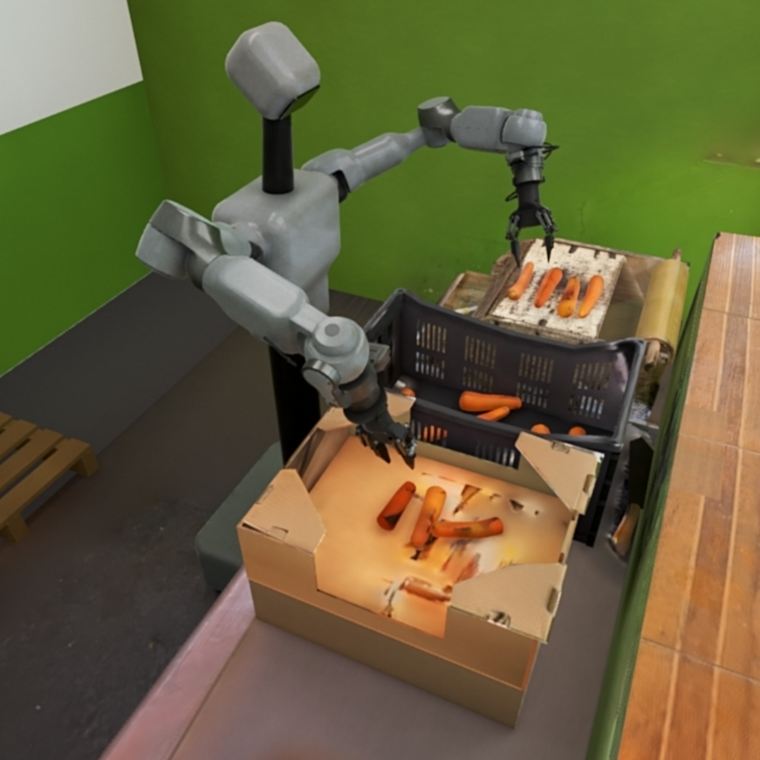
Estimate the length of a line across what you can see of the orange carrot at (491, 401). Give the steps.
Actual size ≈ 14.4 cm
Edges: (460, 401), (520, 401)
Apparent size = 520 - 460 = 60 px
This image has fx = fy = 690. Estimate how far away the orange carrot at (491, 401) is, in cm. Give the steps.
Distance = focal length × actual size / apparent size = 690 × 14.4 / 60 = 165.6 cm
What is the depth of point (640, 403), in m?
1.615
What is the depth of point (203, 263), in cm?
106.3
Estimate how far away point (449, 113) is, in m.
1.733
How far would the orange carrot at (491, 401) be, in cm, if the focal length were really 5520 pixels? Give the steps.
Distance = focal length × actual size / apparent size = 5520 × 14.4 / 60 = 1324.8 cm
